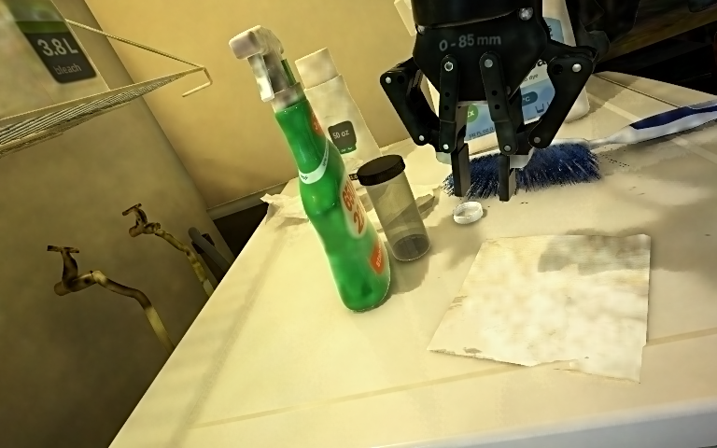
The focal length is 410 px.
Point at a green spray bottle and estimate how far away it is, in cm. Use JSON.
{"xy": [315, 154], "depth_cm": 37.1}
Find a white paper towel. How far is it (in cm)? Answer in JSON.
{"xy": [551, 315], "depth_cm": 30.5}
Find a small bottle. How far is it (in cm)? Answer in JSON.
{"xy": [386, 202], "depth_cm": 41.3}
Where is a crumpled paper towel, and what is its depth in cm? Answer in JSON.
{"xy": [274, 208], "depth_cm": 67.5}
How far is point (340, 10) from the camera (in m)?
0.86
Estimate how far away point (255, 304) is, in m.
0.49
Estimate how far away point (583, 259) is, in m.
0.34
